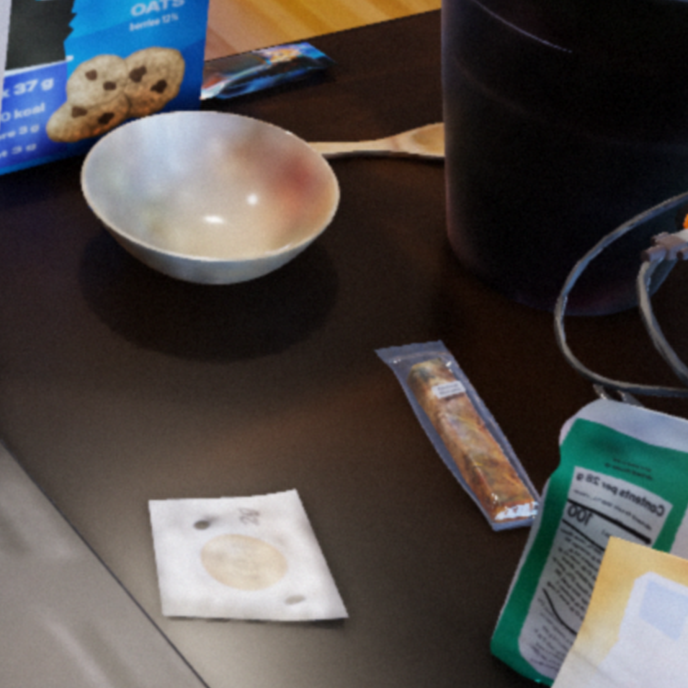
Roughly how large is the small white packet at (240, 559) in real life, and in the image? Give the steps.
Physical span ≈ 8.8 cm
Edges: (156, 565), (323, 554)
Apparent span = √((323 − 156)² + (565 − 554)²) = 167 px
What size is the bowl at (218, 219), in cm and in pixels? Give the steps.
Physical span ≈ 16.2 cm
Edges: (85, 197), (337, 197)
Apparent span = 337 − 85 = 252 px
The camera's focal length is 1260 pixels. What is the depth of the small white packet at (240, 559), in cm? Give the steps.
Distance from the camera = focal length × physical span ÷ apparent span = 1260 × 8.8 ÷ 167 = 66.4 cm
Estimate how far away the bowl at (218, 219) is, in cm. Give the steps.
Distance from the camera = focal length × physical span ÷ apparent span = 1260 × 16.2 ÷ 252 = 81.0 cm
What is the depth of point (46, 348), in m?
0.773
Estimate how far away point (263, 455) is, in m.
0.740
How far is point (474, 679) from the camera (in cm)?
65.2
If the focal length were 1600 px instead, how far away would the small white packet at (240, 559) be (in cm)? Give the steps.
Distance from the camera = focal length × physical span ÷ apparent span = 1600 × 8.8 ÷ 167 = 84.3 cm
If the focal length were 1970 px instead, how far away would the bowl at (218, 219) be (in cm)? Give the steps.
Distance from the camera = focal length × physical span ÷ apparent span = 1970 × 16.2 ÷ 252 = 126.6 cm
